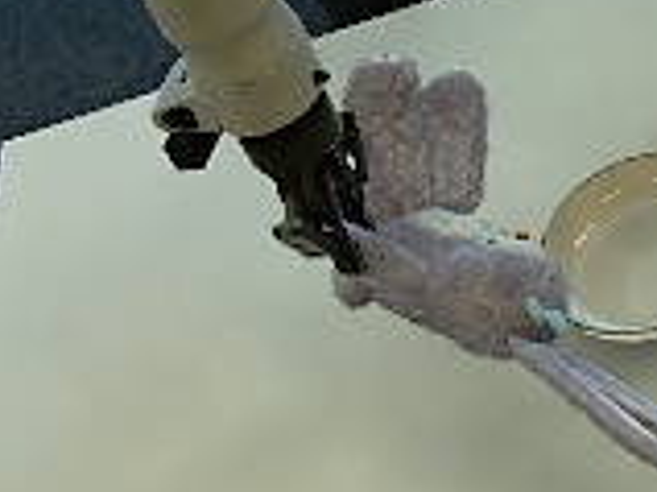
Point (80, 283) has a depth from the camera of one hundred eighty-eight centimetres.
The camera is separated from the purple rabbit doll located at (510, 308) by one hundred forty-one centimetres.
Of point (196, 436) and point (646, 473), the shallower in depth is point (646, 473).
Seen from the camera, point (204, 469) lies at a depth of one hundred sixty-seven centimetres.
Measured in 3D, the distance from the purple rabbit doll located at (510, 308) to point (646, 473) is eighteen centimetres.
The actual distance between point (80, 283) and point (559, 452) is close to fifty-eight centimetres.
